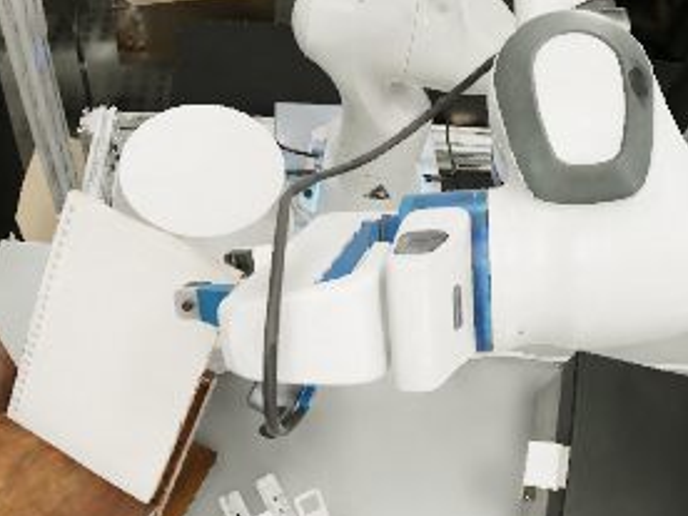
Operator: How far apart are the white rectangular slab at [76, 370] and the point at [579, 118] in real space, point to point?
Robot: 36 centimeters
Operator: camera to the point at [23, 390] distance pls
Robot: 49 centimeters
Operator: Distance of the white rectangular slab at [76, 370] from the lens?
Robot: 48 centimeters
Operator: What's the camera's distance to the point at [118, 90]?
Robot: 209 centimeters
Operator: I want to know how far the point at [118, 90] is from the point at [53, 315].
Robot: 177 centimeters
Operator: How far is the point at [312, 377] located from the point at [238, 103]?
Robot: 150 centimeters
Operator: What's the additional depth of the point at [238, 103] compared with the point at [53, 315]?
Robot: 126 centimeters
